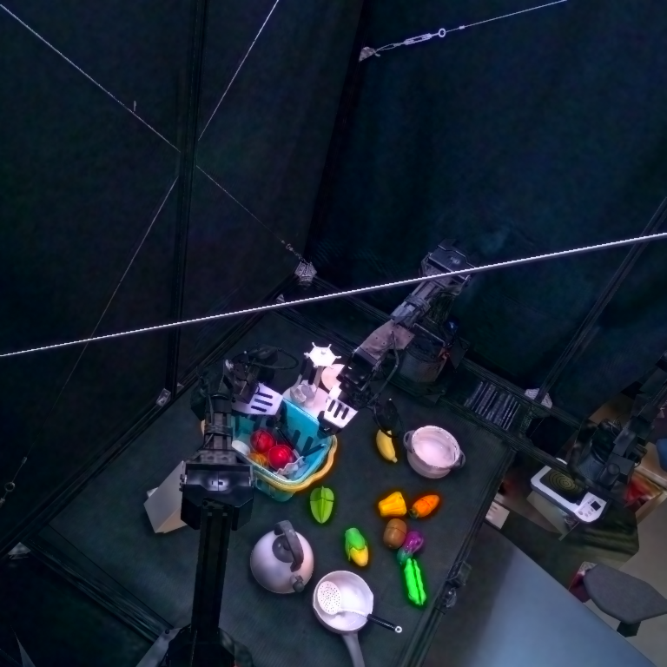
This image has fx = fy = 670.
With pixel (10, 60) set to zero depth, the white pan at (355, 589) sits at 0.60m.
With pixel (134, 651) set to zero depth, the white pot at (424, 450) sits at 0.44m.
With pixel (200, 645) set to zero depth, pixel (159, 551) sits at 0.31m.
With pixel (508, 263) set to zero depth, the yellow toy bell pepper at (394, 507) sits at 1.20m.
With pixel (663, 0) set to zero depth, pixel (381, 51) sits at 0.29m.
